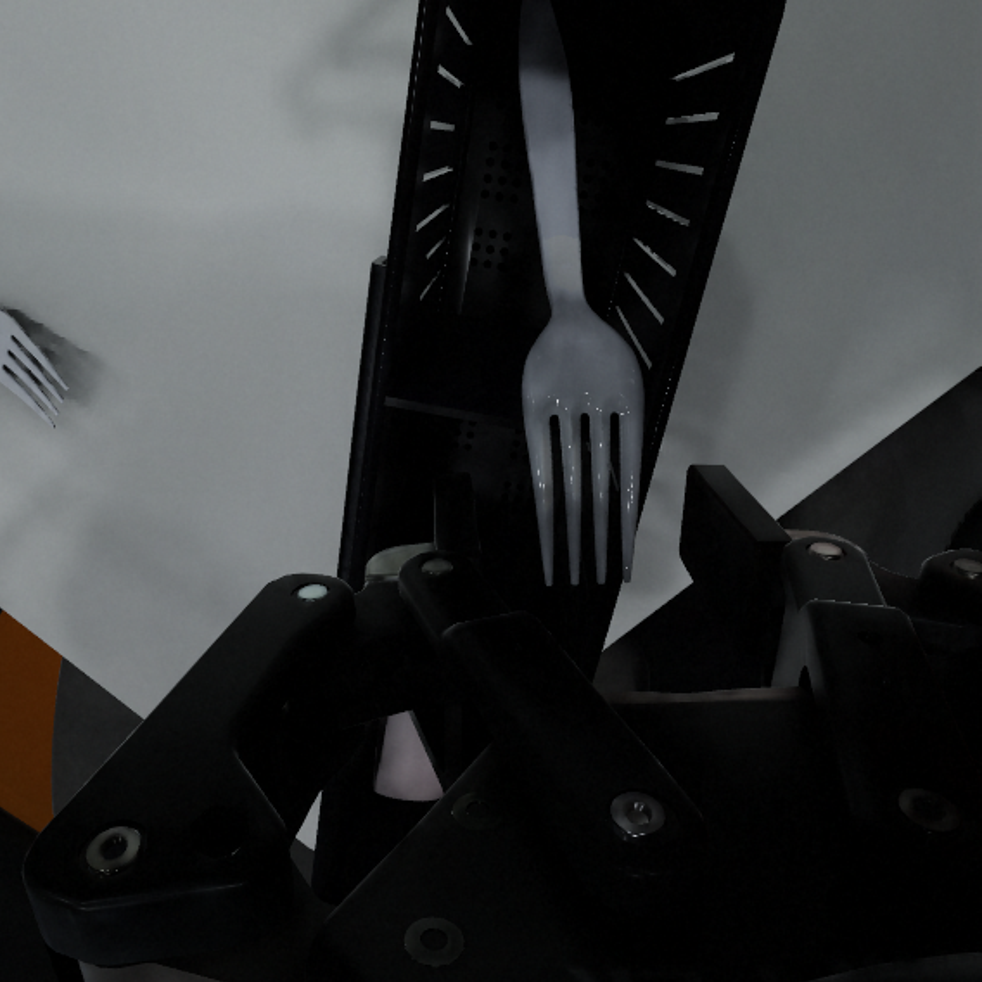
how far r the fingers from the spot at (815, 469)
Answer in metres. 0.151 m
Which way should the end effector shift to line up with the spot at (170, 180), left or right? Left
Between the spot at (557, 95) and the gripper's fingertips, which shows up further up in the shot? The spot at (557, 95)
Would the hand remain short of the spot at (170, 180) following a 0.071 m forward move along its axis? Yes
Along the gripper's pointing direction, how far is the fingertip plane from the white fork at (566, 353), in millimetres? 14 mm
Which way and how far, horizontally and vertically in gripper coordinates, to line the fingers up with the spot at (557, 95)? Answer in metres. Right by 0.004 m, then up by 0.080 m
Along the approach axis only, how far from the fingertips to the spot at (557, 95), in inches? 3.0 in
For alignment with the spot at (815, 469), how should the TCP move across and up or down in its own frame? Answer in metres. Right by 0.105 m, then down by 0.034 m
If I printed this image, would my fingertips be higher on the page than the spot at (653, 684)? Yes
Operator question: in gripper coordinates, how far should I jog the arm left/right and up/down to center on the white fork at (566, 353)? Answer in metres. Left by 0.001 m, then up by 0.029 m
